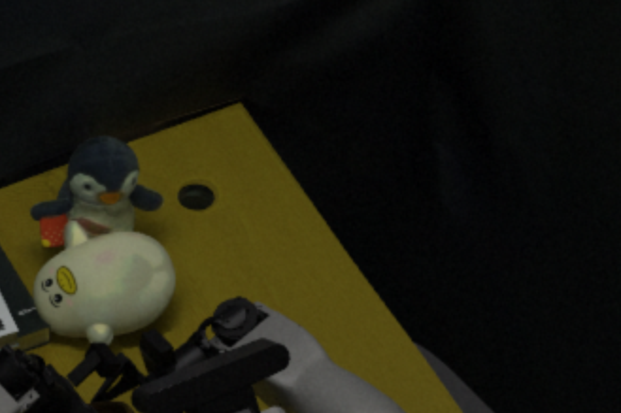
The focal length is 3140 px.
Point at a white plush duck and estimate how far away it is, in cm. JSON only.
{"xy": [78, 295], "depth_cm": 449.7}
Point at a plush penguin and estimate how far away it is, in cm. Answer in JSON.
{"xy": [116, 166], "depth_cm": 451.0}
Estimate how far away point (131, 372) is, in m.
4.25
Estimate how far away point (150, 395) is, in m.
3.37
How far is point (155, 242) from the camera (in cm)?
456.0
